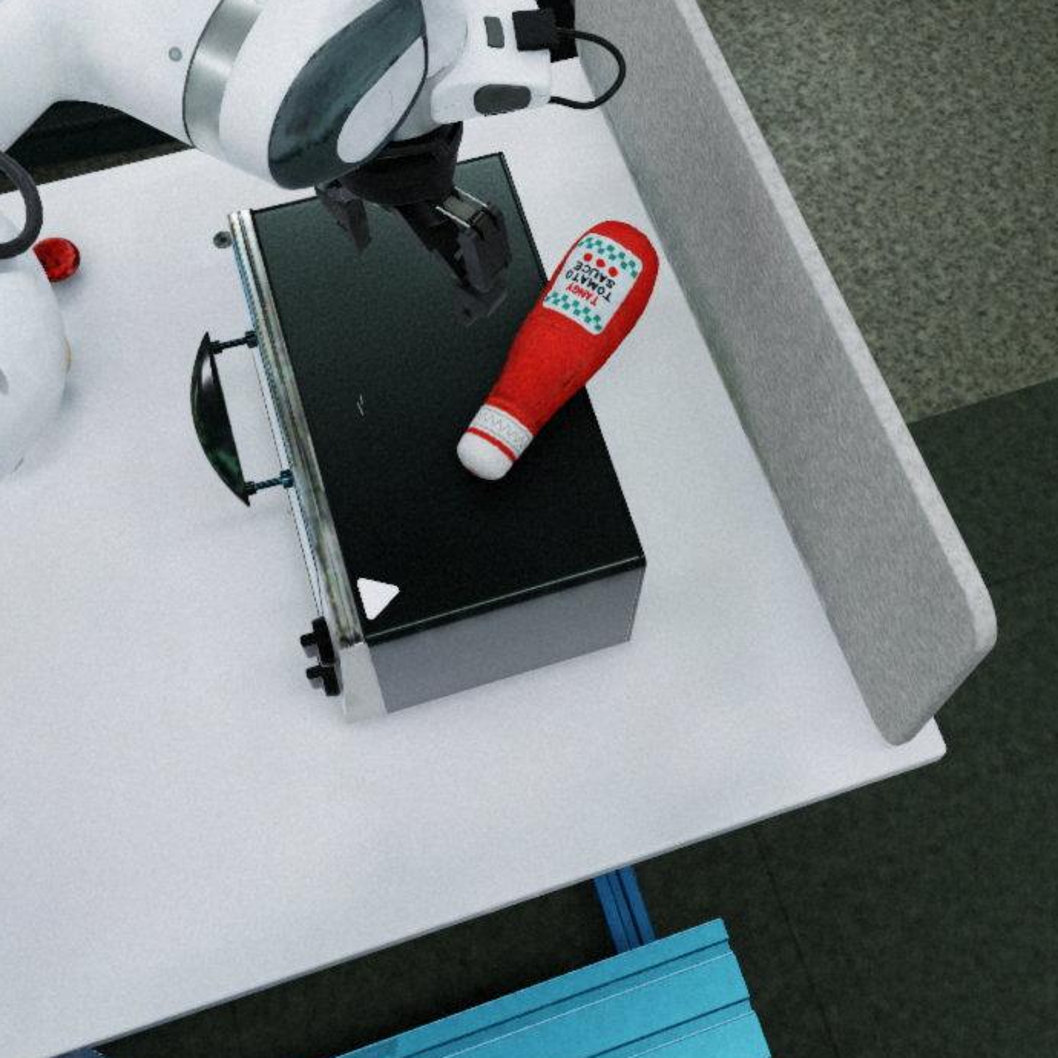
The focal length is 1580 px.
- the red ketchup bottle at (609, 269) depth: 1.164 m
- estimated width of the red ketchup bottle at (609, 269): 0.064 m
- longest extent of the red ketchup bottle at (609, 269): 0.218 m
